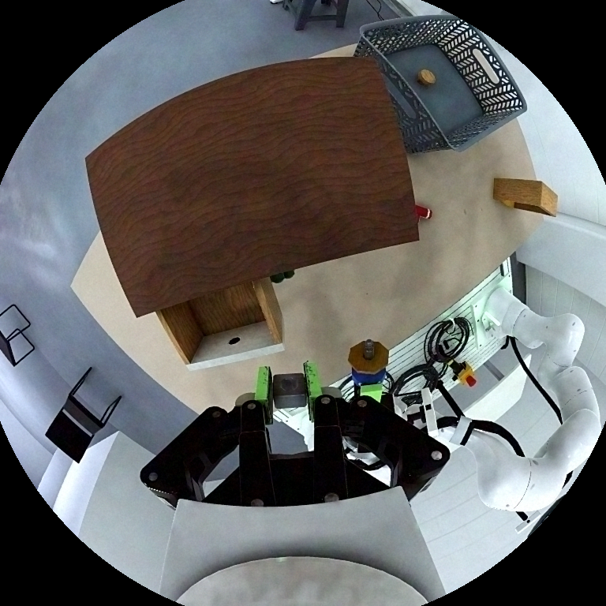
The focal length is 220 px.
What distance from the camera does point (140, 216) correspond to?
0.119m

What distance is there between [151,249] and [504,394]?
1627 millimetres

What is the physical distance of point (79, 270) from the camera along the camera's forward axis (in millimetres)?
334

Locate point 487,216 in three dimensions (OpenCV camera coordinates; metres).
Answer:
(0.426, -0.200, 0.367)

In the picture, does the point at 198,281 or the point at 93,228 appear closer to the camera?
the point at 198,281

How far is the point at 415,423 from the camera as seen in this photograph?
35.6 cm

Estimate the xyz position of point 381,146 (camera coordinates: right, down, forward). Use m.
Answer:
(0.051, -0.102, 0.115)

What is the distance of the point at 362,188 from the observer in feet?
0.418

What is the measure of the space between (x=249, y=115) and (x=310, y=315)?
1.183 ft

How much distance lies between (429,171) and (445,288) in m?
0.254

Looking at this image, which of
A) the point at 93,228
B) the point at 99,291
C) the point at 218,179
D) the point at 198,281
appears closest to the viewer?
the point at 218,179

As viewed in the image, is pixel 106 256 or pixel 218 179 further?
pixel 106 256

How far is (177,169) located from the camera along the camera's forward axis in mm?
110

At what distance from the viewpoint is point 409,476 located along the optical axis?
6.2 centimetres

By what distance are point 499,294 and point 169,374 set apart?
1.057 metres

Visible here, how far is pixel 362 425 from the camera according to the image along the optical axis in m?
0.102

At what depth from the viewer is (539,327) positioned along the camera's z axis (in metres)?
0.396

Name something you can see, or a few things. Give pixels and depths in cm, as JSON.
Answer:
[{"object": "nut", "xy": [286, 385], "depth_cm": 15.2}, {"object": "drawer", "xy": [510, 189], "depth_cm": 29.0}, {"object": "chest", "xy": [216, 149], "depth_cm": 10.9}, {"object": "octagonal wooden disc", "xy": [375, 365], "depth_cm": 20.9}, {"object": "grey plastic basket", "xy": [437, 109], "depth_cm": 26.2}]
